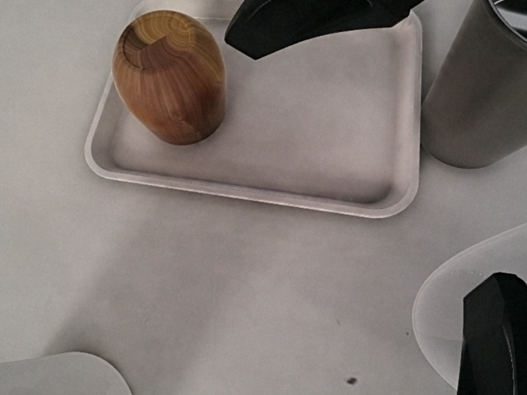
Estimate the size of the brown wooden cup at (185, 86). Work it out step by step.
Physical span ≈ 9.1 cm
Opposite edges: (126, 27), (221, 122)
Apparent span = √((221 - 126)² + (122 - 27)²) = 134 px
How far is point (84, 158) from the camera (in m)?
0.299
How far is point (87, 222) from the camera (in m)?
0.278
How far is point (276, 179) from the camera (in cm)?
26.6
